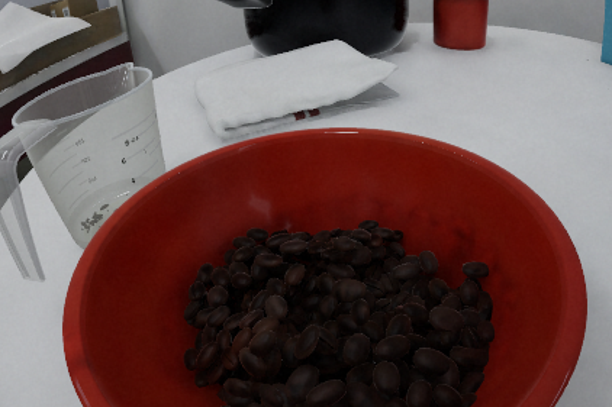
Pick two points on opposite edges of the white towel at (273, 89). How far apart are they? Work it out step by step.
Real span ≈ 17.6 cm
Edges: (203, 107), (385, 62)
Span in the image = √((385 - 203)² + (107 - 62)²) = 187 px
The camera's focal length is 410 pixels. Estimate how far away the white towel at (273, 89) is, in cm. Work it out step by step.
Distance = focal length × real span / span in the image = 410 × 17.6 / 187 = 38.6 cm
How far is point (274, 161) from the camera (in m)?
0.19
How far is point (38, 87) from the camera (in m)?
0.71
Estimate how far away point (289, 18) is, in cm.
46.5
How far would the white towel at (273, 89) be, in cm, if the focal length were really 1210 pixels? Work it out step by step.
Distance = focal length × real span / span in the image = 1210 × 17.6 / 187 = 113.9 cm
